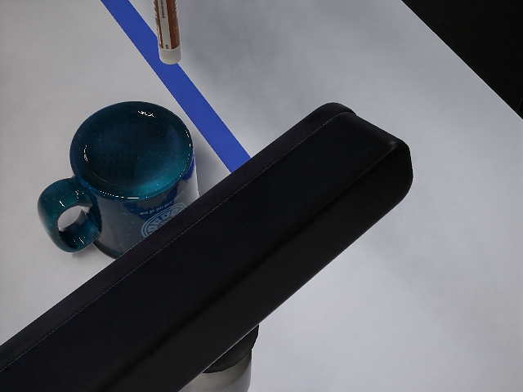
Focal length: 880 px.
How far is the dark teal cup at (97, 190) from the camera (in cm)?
67.5
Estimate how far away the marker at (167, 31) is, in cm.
68.0
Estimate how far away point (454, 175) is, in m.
0.777
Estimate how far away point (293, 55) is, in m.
0.851
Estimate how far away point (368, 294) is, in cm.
71.2
